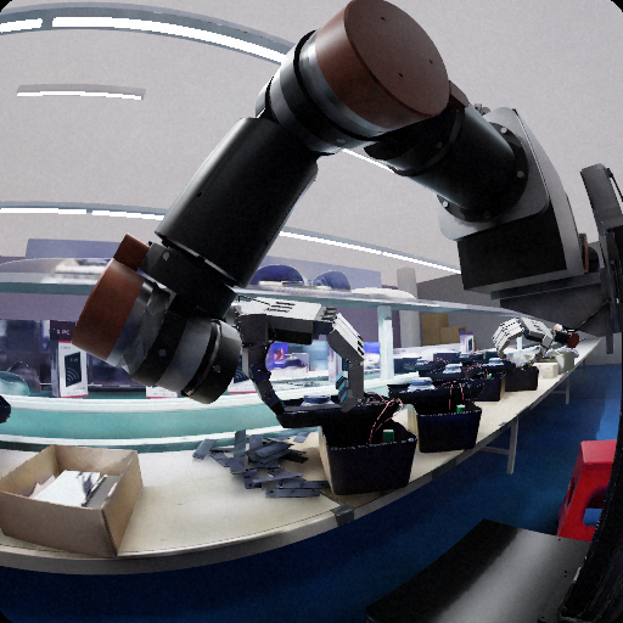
point 433,472 distance to camera ... 45.0 centimeters
distance camera to point 246,606 ... 68.2 centimeters
point 153,551 z distance from camera ... 22.5 centimeters
depth of point 274,456 ... 53.3 centimeters
farther of point 544,233 and point 344,557 ... point 344,557
estimated depth of point 319,281 ... 144.1 centimeters
point 246,606–point 319,281 distance ... 145.9 centimeters
